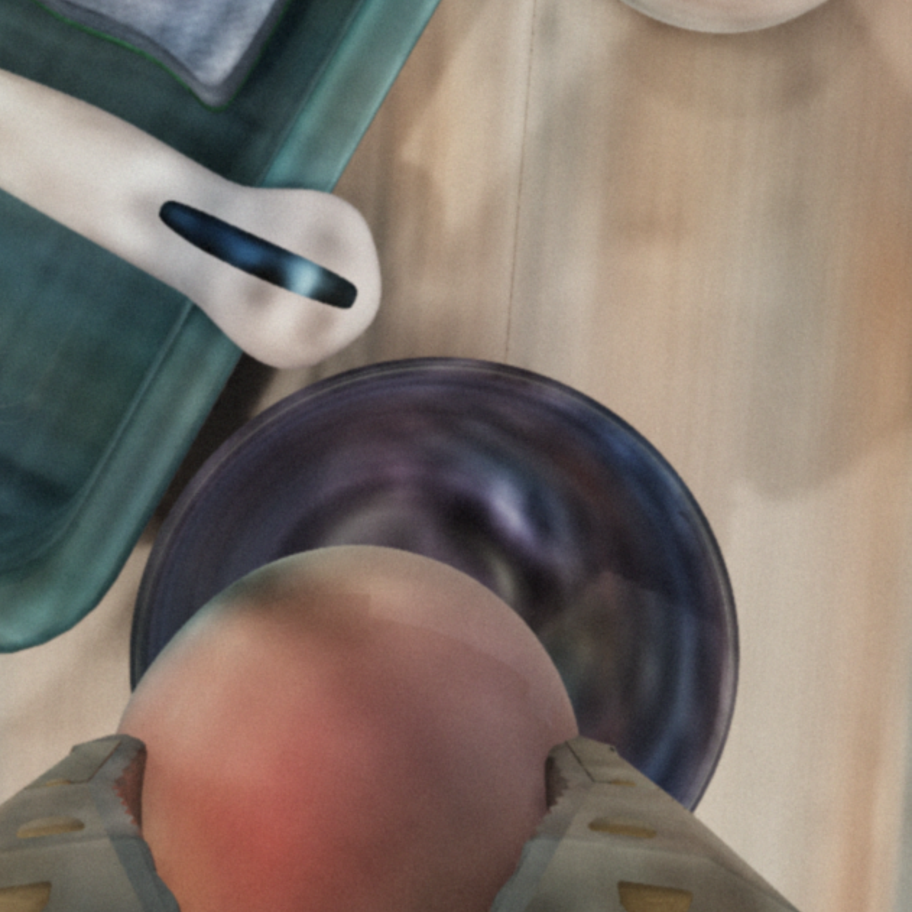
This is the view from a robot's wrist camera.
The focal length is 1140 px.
Input: How far in the gripper's pointing direction does the white brush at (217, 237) lie beyond the fingertips in mm?
Output: 79mm
Input: Which way in the onboard image, up or down, gets the tool pointing at the white brush?
Output: up
Input: quick check: the white brush left or right of the tool tip
Output: left
